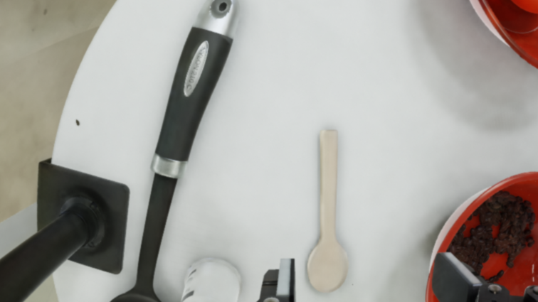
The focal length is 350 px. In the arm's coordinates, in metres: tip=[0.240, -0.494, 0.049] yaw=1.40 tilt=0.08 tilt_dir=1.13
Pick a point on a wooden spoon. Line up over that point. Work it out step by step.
Wooden spoon: pixel (329, 255)
Spot straight below the gripper: (330, 206)
Offset right in the picture: about 0.000 m
Offset up in the picture: about -0.041 m
Picture right, in the arm's axes = (cos(yaw), sin(yaw)) = (cos(1.40), sin(1.40)) = (0.170, 0.985)
Picture up, in the arm's axes = (-sin(yaw), cos(yaw)) = (-0.985, 0.170)
Move = offset right * picture right + offset up * picture up = 0.000 * (0.170, 0.985) + (-0.041) * (-0.985, 0.170) = (0.040, -0.007) m
New position = tip + move = (0.240, -0.494) + (0.040, -0.007) = (0.280, -0.501) m
Distance to move = sqrt(0.040^2 + (-0.007)^2) = 0.041 m
Lined up before moving (within 0.02 m)? 0.041 >= 0.02, so no
